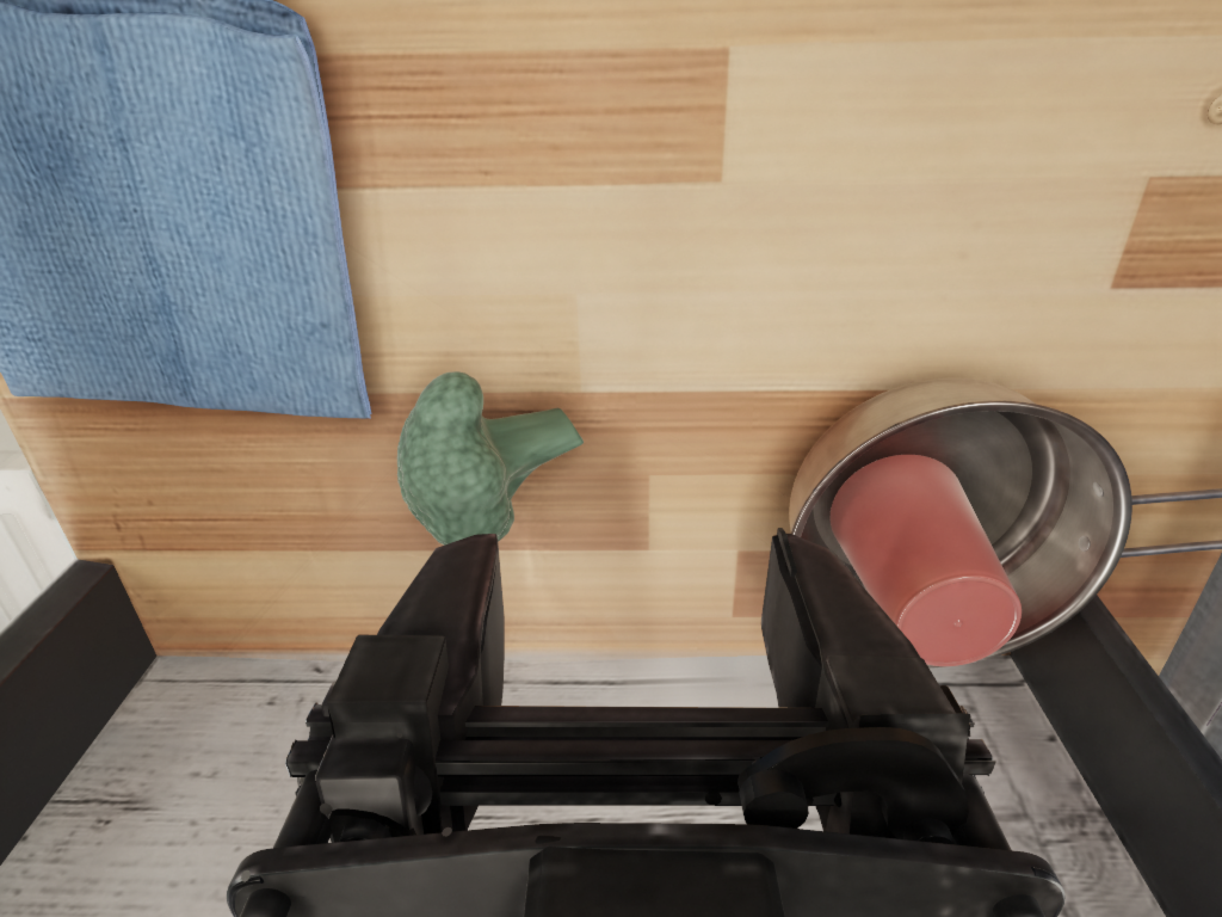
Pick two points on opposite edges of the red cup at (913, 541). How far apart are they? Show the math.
Physical size ≈ 6.3 cm
Endpoints: (872, 462), (976, 661)
Apparent size = √((976 − 872)² + (661 − 462)²) = 225 px
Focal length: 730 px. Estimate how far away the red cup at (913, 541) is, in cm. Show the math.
Depth = focal length × physical size / apparent size = 730 × 6.3 / 225 = 20.4 cm
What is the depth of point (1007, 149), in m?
0.18
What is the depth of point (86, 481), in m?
0.24
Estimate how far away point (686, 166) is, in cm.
18.8
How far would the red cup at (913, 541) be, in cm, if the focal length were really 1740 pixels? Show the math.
Depth = focal length × physical size / apparent size = 1740 × 6.3 / 225 = 48.7 cm
